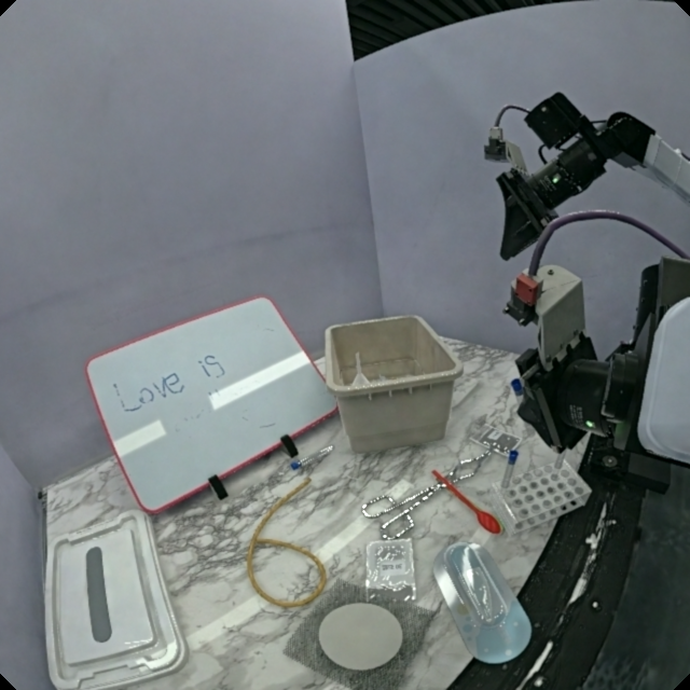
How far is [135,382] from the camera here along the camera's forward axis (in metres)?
0.494

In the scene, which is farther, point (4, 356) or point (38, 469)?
point (38, 469)

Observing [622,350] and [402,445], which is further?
[402,445]

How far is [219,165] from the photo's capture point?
0.647 metres

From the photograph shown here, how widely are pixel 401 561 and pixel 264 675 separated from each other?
8.34 inches

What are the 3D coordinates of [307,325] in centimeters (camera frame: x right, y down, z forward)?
(-10.7, -5.8, 94.3)

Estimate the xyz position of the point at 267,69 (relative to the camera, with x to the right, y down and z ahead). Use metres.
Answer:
(-0.206, -0.736, 0.643)

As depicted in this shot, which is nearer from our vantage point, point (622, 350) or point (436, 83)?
point (622, 350)

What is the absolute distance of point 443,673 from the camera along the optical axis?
196 mm

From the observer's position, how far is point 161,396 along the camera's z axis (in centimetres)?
50.4

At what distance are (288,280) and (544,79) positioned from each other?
0.858 meters

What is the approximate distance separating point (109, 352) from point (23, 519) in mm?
395

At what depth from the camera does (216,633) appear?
253mm

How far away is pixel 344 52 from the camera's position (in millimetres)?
780

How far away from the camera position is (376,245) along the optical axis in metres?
1.065

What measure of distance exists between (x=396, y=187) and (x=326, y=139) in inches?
10.14

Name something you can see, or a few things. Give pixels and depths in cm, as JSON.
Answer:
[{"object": "grey wire gauze", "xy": [348, 639], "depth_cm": 23.9}, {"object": "whiteboard", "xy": [216, 401], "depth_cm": 54.3}, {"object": "white plastic bin lid", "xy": [115, 562], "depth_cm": 31.4}, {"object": "beige plastic bin", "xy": [367, 426], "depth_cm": 50.5}, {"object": "yellow rubber tube", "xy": [322, 570], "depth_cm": 33.3}, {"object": "silver metal utensil", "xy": [441, 483], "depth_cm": 44.0}]

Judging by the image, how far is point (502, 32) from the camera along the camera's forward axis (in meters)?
0.488
